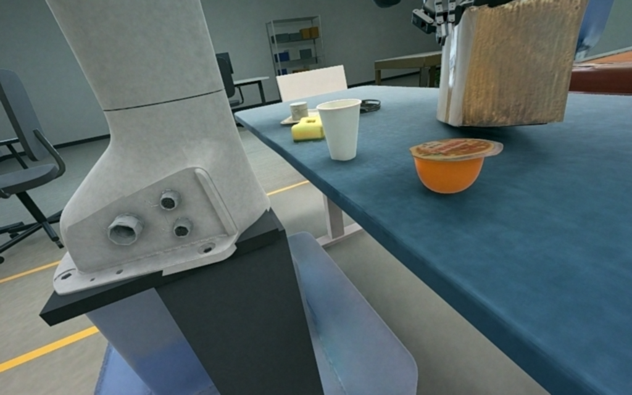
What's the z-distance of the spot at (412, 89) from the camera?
1034mm
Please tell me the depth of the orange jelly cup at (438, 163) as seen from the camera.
270mm
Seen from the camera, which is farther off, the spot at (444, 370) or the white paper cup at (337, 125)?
the spot at (444, 370)
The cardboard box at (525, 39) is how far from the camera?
334mm
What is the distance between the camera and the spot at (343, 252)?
1351mm
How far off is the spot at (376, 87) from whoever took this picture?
1233mm
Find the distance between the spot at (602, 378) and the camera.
130mm
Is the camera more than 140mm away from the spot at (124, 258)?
yes
